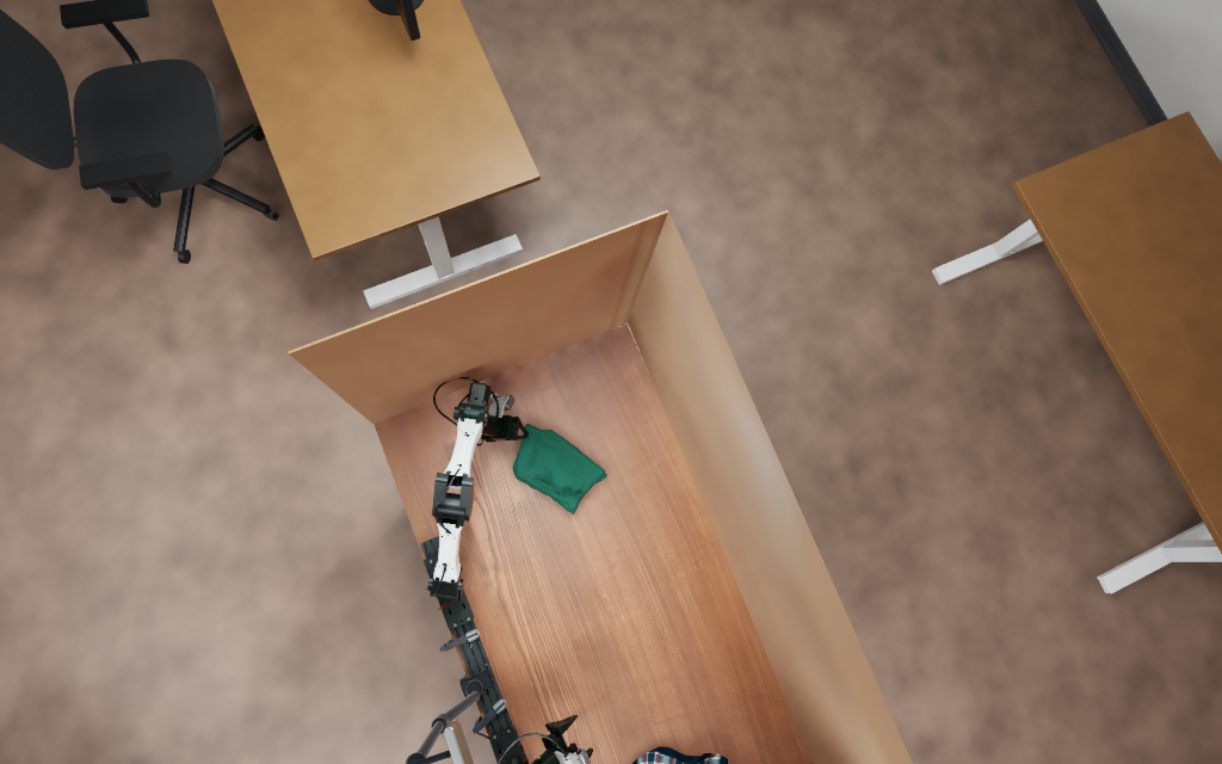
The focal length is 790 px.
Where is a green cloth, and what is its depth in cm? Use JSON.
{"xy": [538, 468], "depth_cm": 226.4}
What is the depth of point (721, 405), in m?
1.806
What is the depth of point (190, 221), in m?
3.150
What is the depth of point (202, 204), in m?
3.170
